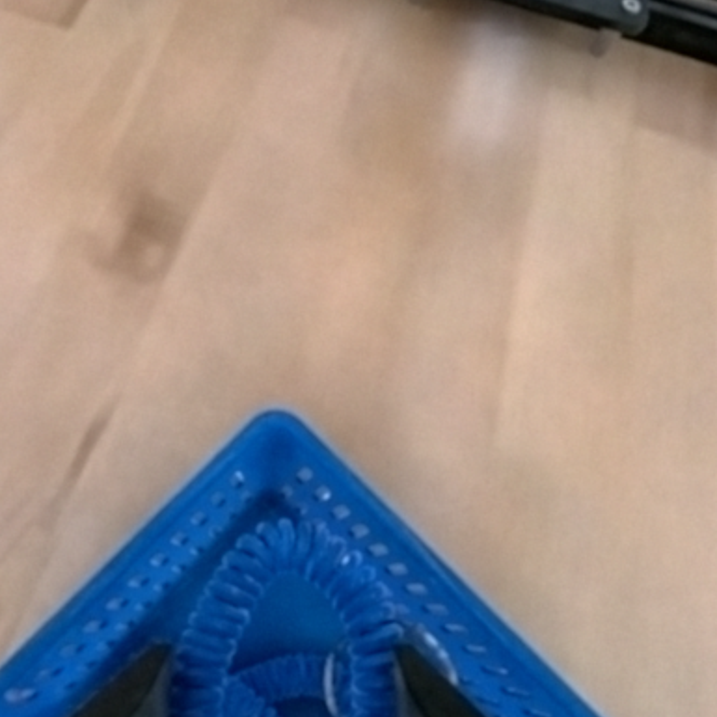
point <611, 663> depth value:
0.208 meters
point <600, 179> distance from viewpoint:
0.273 meters
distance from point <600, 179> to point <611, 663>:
0.204 meters
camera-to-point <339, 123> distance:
0.251 meters
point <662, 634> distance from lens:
0.215 meters
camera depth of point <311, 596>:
0.187 meters
